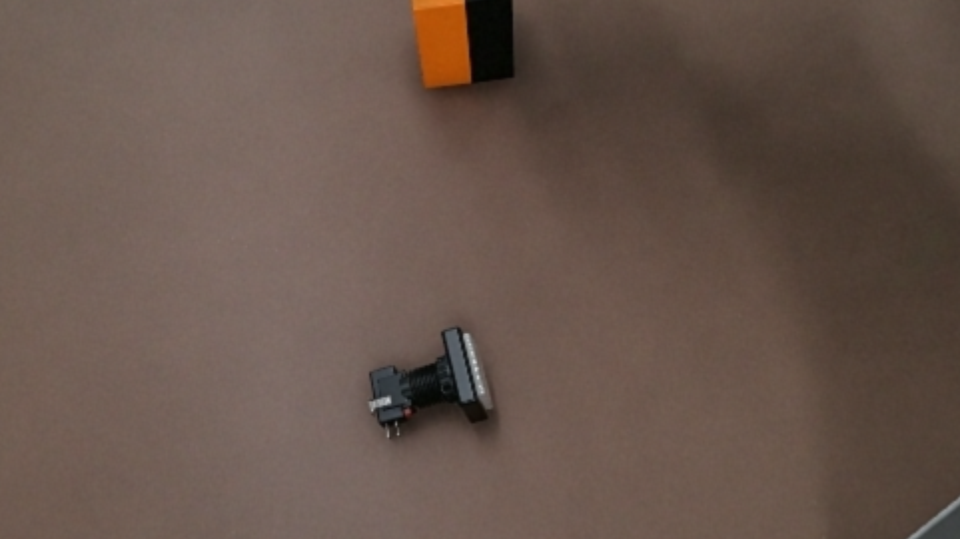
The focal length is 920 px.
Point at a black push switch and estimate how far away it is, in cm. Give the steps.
Pixel: (438, 388)
Opposite edges: (369, 398), (482, 370)
Size in pixels = sqrt((482 - 369)^2 + (398 - 370)^2) = 116 px
Actual size: about 6.8 cm
Distance = focal length * actual size / size in pixels = 920 * 6.8 / 116 = 53.9 cm
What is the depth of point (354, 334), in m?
0.57
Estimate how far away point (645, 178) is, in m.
0.60
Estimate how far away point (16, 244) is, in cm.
62.8
